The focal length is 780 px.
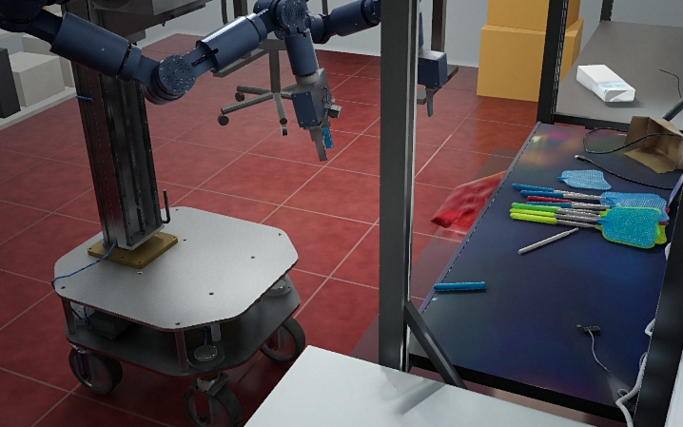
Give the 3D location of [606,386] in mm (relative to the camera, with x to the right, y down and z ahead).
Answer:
(404, 264, 1187)

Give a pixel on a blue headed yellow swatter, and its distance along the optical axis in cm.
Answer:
[605, 223], 159.5 cm

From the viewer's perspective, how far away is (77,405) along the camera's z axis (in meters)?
2.197

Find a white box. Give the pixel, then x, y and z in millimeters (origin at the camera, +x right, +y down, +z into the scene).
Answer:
(593,80), at (749, -396, 2325)

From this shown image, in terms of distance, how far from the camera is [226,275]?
6.683ft

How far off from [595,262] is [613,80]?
0.996 m

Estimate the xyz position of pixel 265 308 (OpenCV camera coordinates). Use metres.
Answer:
(-0.209, 0.262, 2.148)

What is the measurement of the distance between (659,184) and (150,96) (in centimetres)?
115.3

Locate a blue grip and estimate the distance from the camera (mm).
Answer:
(447, 287), 1419 mm

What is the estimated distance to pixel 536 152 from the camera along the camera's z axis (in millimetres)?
1972

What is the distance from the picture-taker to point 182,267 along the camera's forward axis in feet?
6.804

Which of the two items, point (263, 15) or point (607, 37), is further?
point (607, 37)

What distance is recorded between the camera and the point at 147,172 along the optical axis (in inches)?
82.32

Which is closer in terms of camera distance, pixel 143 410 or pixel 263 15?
pixel 263 15

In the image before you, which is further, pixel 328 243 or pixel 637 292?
pixel 328 243

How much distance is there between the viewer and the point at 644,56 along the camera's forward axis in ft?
8.754

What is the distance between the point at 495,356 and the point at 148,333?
110.4 centimetres

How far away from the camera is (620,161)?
1.917 m

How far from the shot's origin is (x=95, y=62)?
147.1cm

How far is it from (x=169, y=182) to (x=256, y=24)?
2025mm
